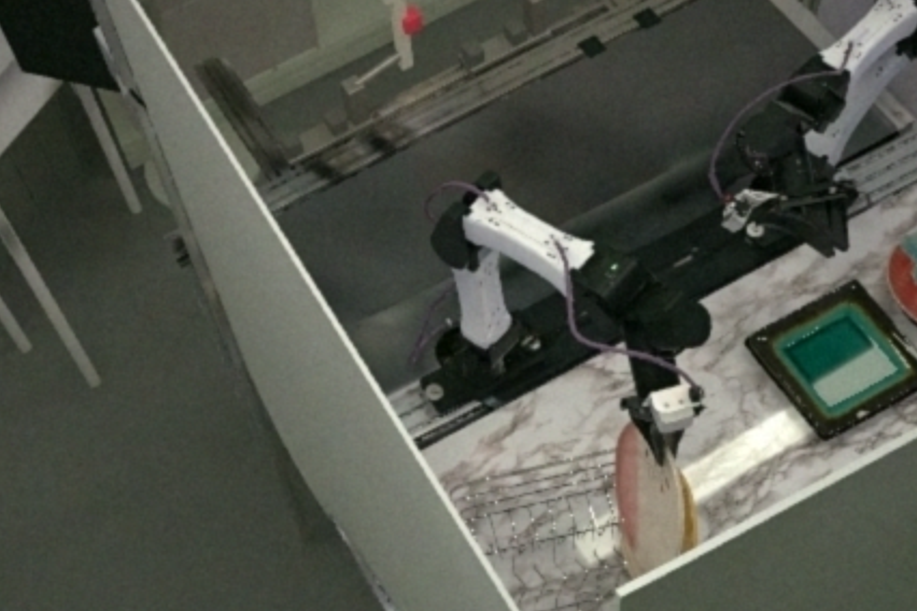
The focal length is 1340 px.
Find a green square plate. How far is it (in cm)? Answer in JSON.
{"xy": [840, 338], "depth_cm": 211.4}
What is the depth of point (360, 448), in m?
1.368
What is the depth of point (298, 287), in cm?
121.2
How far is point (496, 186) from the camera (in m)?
1.753
